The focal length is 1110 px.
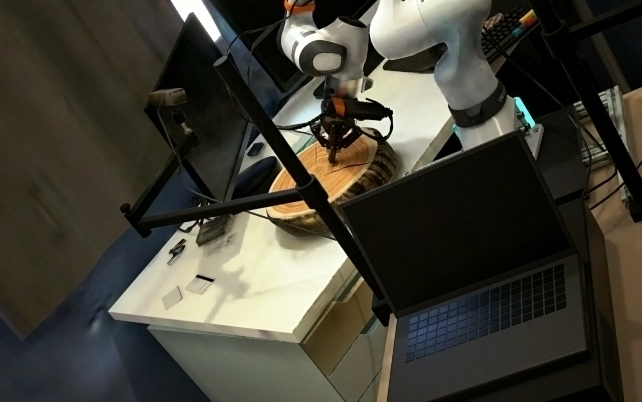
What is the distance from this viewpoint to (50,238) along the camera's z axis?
9.009 ft

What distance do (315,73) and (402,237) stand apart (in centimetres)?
72.8

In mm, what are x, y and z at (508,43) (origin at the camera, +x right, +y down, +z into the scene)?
(475, -398, 2801)

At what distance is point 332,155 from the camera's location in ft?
8.751

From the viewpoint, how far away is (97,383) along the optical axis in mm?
2911

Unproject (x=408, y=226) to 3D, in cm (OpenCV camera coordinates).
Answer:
(14.6, 4.3, 186.3)

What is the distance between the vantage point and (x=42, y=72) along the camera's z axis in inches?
107.79

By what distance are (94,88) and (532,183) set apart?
1.449 meters

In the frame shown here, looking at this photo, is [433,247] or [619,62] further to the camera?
[619,62]

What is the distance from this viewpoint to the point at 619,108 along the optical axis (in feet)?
7.395

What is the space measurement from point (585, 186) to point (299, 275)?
2.408 feet

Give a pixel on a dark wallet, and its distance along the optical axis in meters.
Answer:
[213, 226], 2.904 meters

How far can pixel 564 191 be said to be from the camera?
2111mm

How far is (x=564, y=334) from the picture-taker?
5.444ft

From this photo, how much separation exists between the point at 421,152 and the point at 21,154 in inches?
38.38

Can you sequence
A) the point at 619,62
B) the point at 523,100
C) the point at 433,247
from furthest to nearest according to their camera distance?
1. the point at 619,62
2. the point at 523,100
3. the point at 433,247

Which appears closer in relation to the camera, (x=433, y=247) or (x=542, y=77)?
(x=433, y=247)

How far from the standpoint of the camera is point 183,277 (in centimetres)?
282.0
